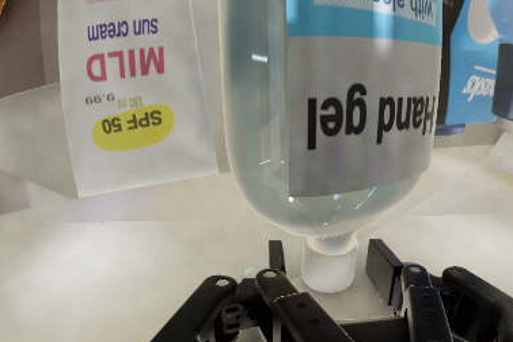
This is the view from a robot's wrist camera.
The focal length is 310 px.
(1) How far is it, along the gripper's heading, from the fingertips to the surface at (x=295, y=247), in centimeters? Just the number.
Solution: 3
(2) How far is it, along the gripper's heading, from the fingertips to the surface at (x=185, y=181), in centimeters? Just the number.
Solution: 14
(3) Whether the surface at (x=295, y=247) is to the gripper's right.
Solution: No.
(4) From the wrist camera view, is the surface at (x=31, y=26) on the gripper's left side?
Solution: Yes.
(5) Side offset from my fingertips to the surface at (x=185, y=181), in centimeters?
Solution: left: 11
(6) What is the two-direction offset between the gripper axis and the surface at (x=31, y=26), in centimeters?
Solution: left: 20; up: 16
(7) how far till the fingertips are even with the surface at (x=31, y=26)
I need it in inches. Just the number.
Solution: 1
